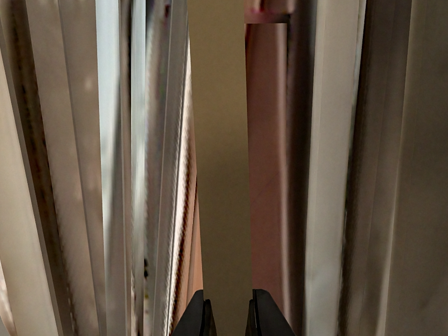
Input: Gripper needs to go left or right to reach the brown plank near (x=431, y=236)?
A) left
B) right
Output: B)
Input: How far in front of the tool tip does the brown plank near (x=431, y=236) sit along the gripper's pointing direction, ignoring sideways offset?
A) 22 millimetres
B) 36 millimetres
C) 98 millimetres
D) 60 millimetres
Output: C)
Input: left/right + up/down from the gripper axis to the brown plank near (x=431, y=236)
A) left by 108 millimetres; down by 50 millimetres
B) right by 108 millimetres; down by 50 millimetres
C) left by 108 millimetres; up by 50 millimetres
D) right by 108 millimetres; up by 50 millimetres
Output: B)
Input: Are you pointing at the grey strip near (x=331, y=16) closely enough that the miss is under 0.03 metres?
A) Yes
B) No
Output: B)
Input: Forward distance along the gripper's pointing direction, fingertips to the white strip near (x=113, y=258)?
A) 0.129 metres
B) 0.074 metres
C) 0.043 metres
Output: B)
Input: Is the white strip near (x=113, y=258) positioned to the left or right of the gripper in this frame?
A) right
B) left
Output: B)
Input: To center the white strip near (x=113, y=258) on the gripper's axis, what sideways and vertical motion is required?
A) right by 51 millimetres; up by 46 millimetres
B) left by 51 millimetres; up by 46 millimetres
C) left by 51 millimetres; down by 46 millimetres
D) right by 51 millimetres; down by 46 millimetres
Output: C)
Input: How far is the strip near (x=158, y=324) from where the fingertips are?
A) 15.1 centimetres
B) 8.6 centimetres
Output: A)
